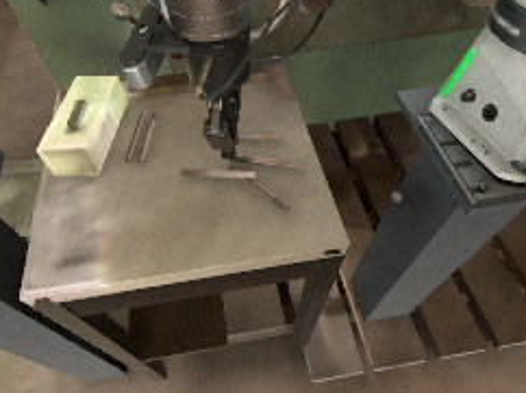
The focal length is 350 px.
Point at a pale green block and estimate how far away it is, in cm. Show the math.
Location: (98, 133)
Opposite edges: (60, 175), (110, 76)
Apparent size = sqrt((110 - 60)^2 + (175 - 76)^2) = 111 px
Physical size ≈ 20.5 cm
Depth = focal length * physical size / apparent size = 350 * 20.5 / 111 = 64.6 cm
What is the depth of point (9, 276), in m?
0.591
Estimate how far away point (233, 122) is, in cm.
45.2
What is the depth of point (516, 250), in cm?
112.6
